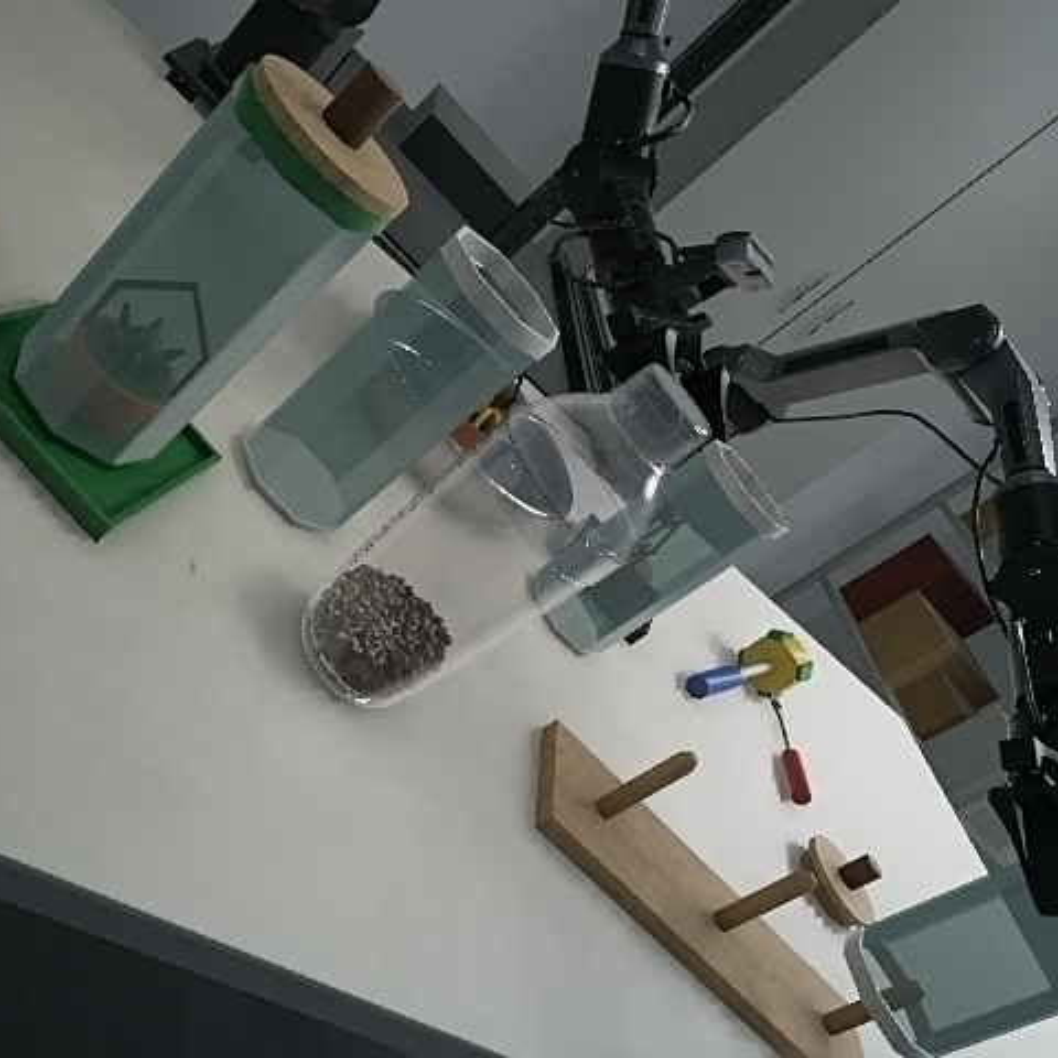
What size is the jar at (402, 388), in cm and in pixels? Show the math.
True span ≈ 19.6 cm
Edges: (275, 512), (520, 275)
Span in pixels = √((520 - 275)² + (512 - 275)²) = 341 px
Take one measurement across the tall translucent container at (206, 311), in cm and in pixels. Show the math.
True span ≈ 8.2 cm
Edges: (121, 222), (254, 356)
Span in pixels = √((254 - 121)² + (356 - 222)²) = 189 px
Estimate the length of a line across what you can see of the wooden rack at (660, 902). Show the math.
True span ≈ 29.7 cm
Edges: (544, 725), (865, 1024)
Span in pixels = √((865 - 544)² + (1024 - 725)²) = 439 px
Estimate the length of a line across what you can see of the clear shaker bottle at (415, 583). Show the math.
True span ≈ 7.9 cm
Edges: (377, 533), (473, 658)
Span in pixels = √((473 - 377)² + (658 - 533)²) = 158 px
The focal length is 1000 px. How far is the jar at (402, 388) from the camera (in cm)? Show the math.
Depth = focal length × true span / span in pixels = 1000 × 19.6 / 341 = 57.5 cm
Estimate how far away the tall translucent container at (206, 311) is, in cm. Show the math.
Depth = focal length × true span / span in pixels = 1000 × 8.2 / 189 = 43.4 cm
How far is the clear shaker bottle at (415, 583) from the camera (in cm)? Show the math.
Depth = focal length × true span / span in pixels = 1000 × 7.9 / 158 = 50.0 cm
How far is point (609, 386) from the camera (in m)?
1.44
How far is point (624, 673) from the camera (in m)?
0.84
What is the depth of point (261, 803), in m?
0.43
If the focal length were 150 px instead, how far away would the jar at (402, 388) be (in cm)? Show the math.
Depth = focal length × true span / span in pixels = 150 × 19.6 / 341 = 8.6 cm
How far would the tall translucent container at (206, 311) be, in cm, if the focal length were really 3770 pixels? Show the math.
Depth = focal length × true span / span in pixels = 3770 × 8.2 / 189 = 163.6 cm
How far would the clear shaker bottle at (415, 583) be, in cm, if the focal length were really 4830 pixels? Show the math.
Depth = focal length × true span / span in pixels = 4830 × 7.9 / 158 = 241.5 cm
